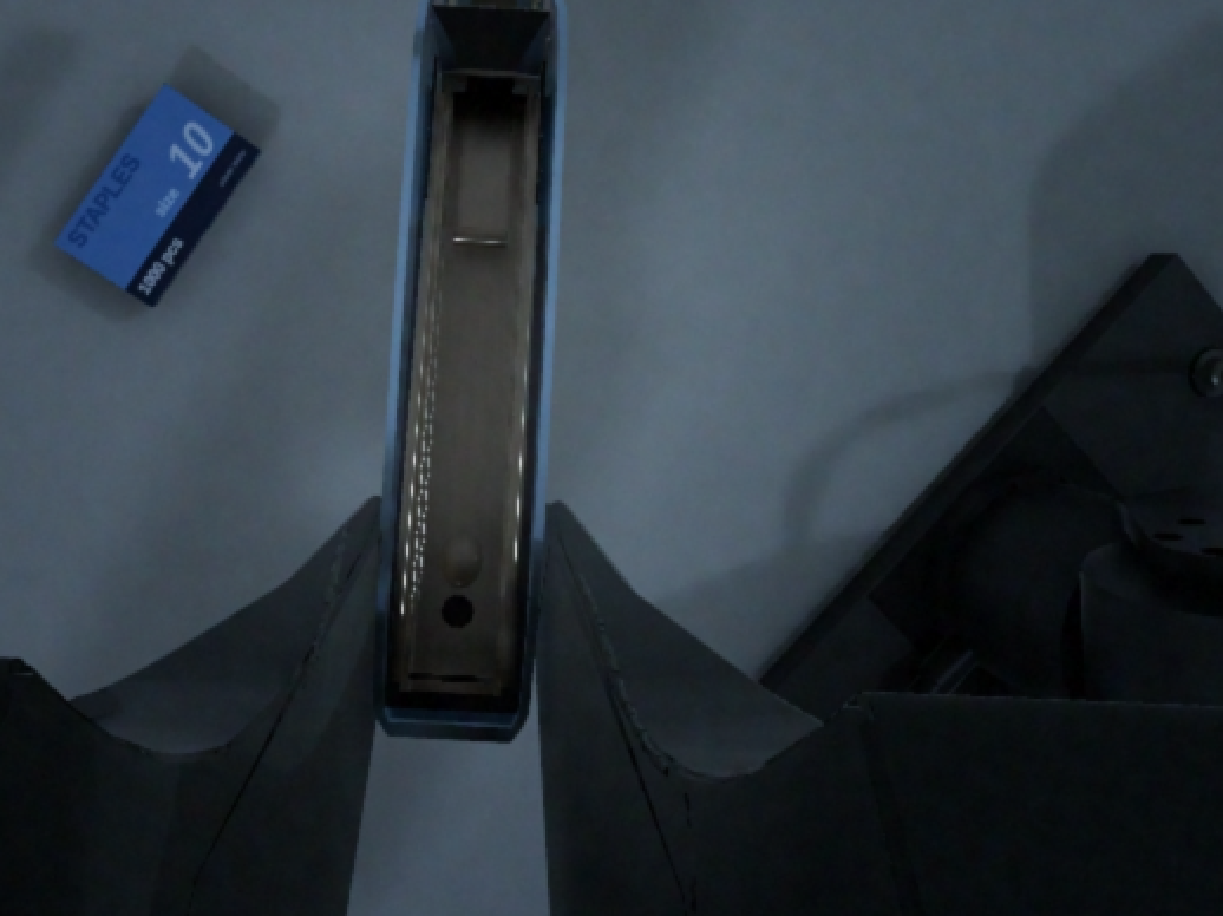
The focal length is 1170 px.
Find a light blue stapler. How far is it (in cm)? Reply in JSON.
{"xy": [508, 213], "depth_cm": 14.6}
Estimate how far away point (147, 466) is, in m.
0.315
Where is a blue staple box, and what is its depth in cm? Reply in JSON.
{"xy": [123, 218], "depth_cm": 29.4}
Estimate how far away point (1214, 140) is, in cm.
37.2
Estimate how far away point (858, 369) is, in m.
0.355
